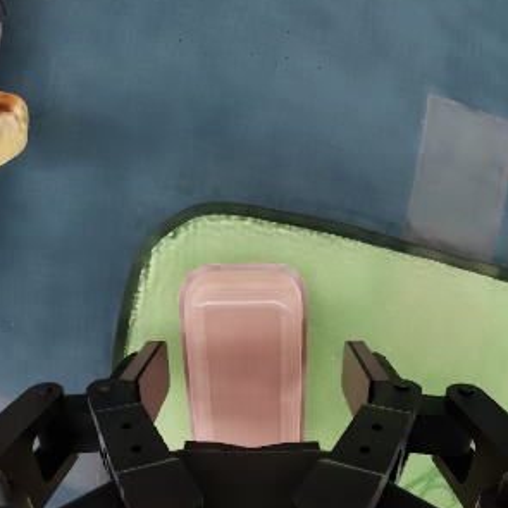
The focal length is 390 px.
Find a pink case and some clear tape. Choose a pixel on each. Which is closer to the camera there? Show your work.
Pink case: at (266, 331), depth ≈ 13.8 cm
Clear tape: at (457, 173), depth ≈ 16.0 cm
Comparison: 13.8 < 16.0
Answer: pink case
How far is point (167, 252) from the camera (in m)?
0.157
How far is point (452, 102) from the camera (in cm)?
15.4
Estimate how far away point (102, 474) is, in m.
0.181
